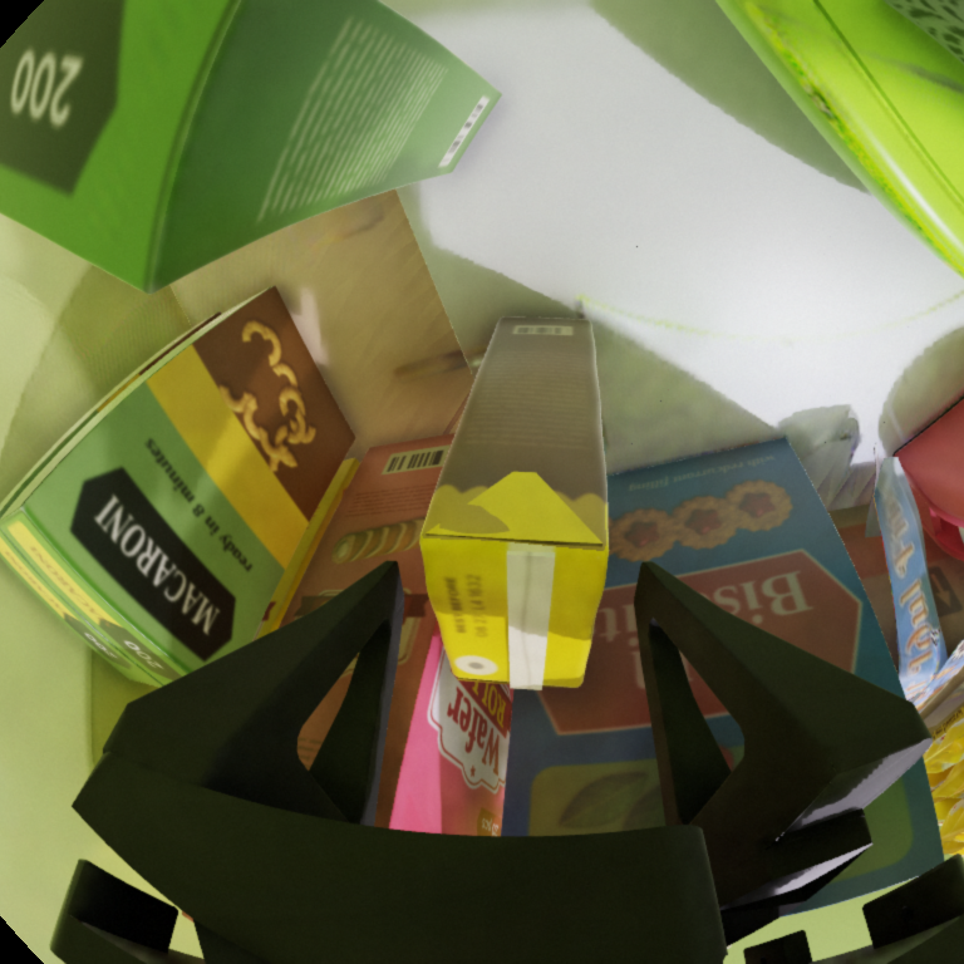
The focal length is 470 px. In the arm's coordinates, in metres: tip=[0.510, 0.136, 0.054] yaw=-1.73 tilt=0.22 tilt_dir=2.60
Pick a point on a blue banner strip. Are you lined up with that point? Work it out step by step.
Blue banner strip: pixel (915, 590)
Spot straight below the gripper: (540, 372)
Gap right in the picture ~ 0.182 m
Gap up in the picture ~ -0.047 m
Picture right, in the arm's axes = (cos(yaw), sin(yaw)) = (cos(-1.73), sin(-1.73)) = (-0.159, -0.987)
Picture up, in the arm's axes = (-sin(yaw), cos(yaw)) = (0.987, -0.159)
Move = gap right * picture right + gap up * picture up = 0.182 * (-0.159, -0.987) + (-0.047) * (0.987, -0.159) = (-0.075, -0.172) m
New position = tip + move = (0.510, 0.136) + (-0.075, -0.172) = (0.435, -0.036) m
Length of the move = sqrt((-0.075)**2 + (-0.172)**2) = 0.188 m
Lined up (within 0.02 m)? 0.188 >= 0.02, so no
